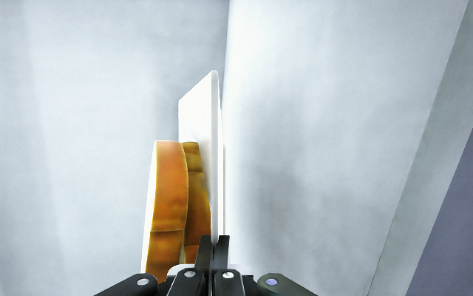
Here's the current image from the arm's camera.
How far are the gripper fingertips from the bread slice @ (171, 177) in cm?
5.3

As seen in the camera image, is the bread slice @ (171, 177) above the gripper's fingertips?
yes

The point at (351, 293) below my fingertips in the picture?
yes

